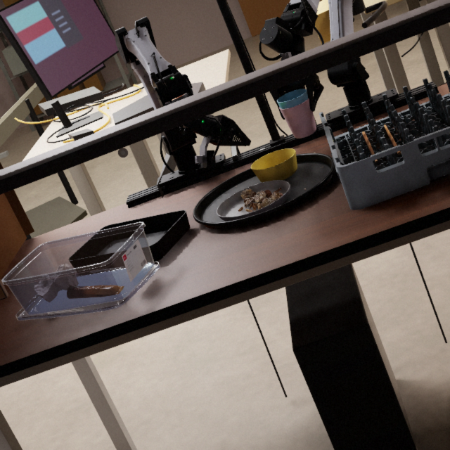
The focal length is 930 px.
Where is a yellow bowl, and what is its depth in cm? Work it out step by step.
Pixel: (278, 159)
Edges: (253, 171), (296, 161)
Span in the image = √((296 − 253)² + (171 − 161)²) = 44 px
Real span ≈ 10.9 cm
Depth = focal length × real span / span in the image = 930 × 10.9 / 44 = 230.4 cm
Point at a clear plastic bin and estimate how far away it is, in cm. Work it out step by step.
Pixel: (96, 268)
Edges: (8, 287), (152, 256)
Span in the image = √((152 − 8)² + (287 − 256)²) = 147 px
Real span ≈ 32.9 cm
Depth = focal length × real span / span in the image = 930 × 32.9 / 147 = 208.1 cm
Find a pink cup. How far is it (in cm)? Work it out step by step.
Pixel: (300, 114)
Edges: (294, 106), (304, 137)
Span in the image = √((304 − 294)² + (137 − 106)²) = 33 px
Real span ≈ 8.2 cm
Depth = focal length × real span / span in the image = 930 × 8.2 / 33 = 231.1 cm
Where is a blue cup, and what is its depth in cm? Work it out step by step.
Pixel: (290, 98)
Edges: (278, 104), (307, 93)
Span in the image = √((307 − 278)² + (104 − 93)²) = 31 px
Real span ≈ 7.3 cm
Depth = focal length × real span / span in the image = 930 × 7.3 / 31 = 219.0 cm
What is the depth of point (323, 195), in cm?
209.8
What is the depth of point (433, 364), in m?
2.678
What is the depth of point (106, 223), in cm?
253.9
